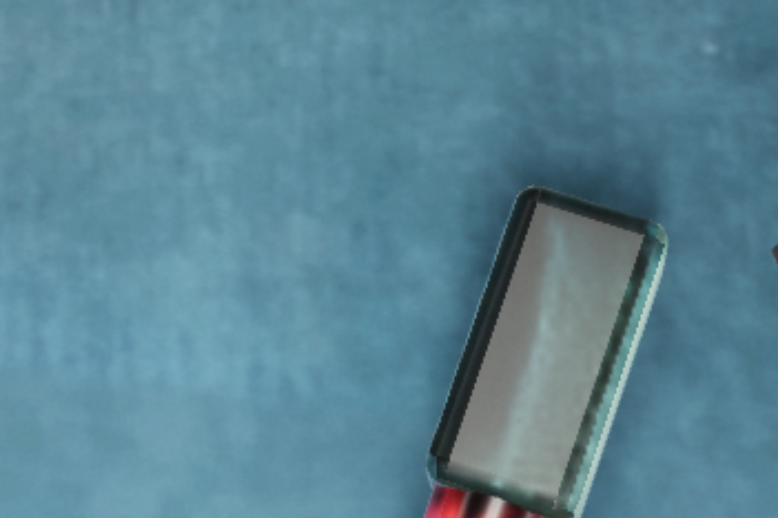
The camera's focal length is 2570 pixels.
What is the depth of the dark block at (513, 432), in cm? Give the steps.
Real span ≈ 3.6 cm
Opposite edges: (443, 409), (598, 461)
Span in the image = √((598 - 443)² + (461 - 409)²) = 163 px
Depth = focal length · real span / span in the image = 2570 · 3.6 / 163 = 56.8 cm
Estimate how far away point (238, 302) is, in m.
0.612
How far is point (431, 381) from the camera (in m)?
0.605
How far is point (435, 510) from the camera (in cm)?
57.2
